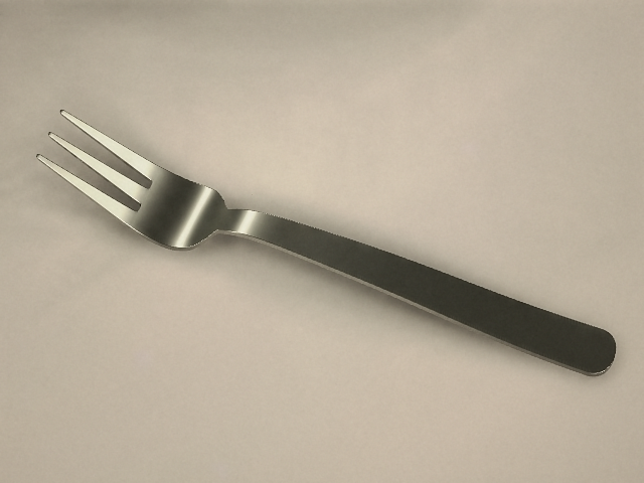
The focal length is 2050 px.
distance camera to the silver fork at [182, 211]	65.0 centimeters
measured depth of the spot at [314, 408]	61.7 centimeters
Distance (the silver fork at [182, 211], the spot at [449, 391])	10.4 centimeters
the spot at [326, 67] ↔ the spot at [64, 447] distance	15.8 centimeters
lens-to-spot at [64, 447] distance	61.2 centimeters
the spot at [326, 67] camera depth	68.1 centimeters
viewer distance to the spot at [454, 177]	65.8 centimeters
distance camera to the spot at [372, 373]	62.3 centimeters
